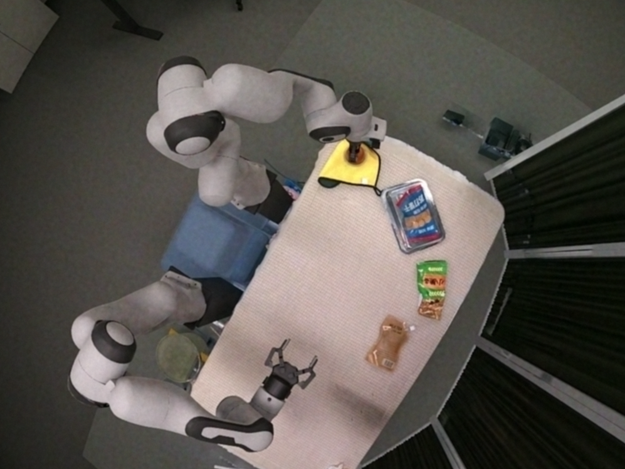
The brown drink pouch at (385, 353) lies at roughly 1.2 meters from the camera.
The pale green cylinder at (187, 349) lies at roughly 1.8 meters from the camera.
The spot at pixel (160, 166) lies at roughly 2.2 meters from the camera.
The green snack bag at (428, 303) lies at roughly 1.2 meters from the camera.
